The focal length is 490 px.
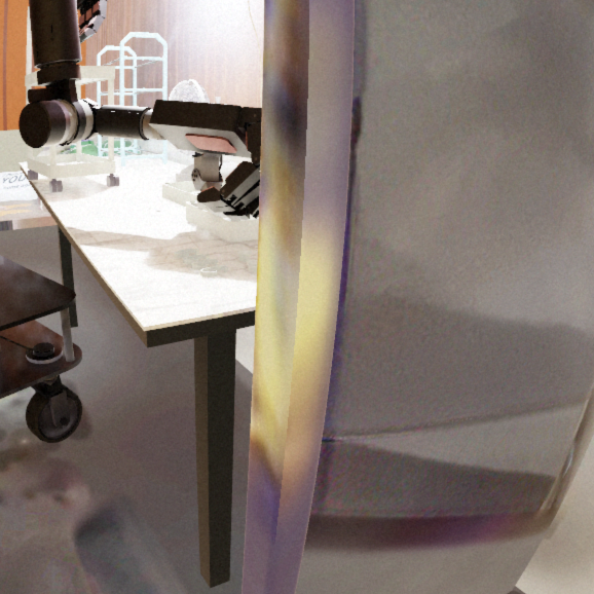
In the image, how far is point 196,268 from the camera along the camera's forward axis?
527 millimetres

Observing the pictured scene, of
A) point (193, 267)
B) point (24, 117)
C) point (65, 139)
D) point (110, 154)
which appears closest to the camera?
point (193, 267)

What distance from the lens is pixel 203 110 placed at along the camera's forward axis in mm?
598

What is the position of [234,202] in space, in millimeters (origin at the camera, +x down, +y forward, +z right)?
(-122, 623, -81)

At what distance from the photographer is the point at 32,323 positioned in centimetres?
115.3

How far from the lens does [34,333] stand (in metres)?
1.10

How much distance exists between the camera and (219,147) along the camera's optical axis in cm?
65.7

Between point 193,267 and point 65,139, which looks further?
point 65,139

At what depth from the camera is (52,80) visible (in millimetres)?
597

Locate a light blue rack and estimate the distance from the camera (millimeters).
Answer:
(165, 73), 1344 millimeters

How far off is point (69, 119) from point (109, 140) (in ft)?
1.23

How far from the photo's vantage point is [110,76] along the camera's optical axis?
3.009 ft

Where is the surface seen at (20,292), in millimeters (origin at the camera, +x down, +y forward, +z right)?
(2, 974, -620)

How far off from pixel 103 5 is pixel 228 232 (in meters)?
0.82

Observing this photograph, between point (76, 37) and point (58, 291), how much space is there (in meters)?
0.59

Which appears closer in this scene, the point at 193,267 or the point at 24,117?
the point at 193,267

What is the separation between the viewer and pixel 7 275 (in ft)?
3.47

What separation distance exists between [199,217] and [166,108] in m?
0.17
